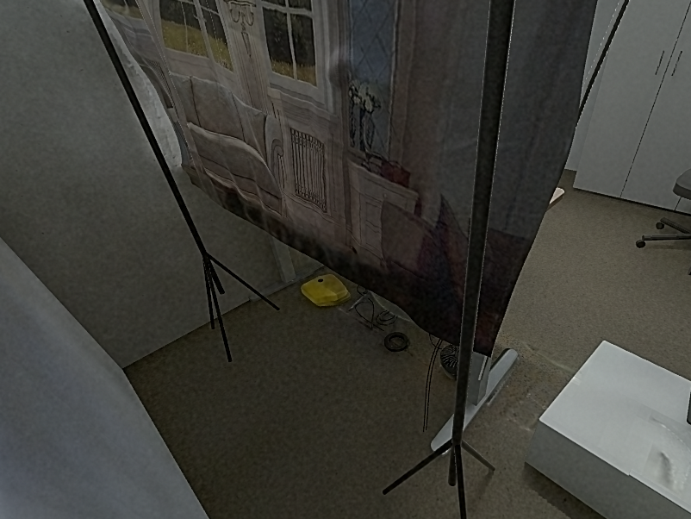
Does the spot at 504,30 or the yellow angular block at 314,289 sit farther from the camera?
yellow angular block at 314,289
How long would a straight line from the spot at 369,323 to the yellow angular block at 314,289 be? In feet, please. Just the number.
1.4
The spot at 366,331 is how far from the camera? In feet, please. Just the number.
6.4
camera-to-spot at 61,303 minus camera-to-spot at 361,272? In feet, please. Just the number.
2.4
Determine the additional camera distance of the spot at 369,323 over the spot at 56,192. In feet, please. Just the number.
1.2
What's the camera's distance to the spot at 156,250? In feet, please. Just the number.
6.3
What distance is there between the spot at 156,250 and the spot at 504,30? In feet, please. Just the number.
6.1
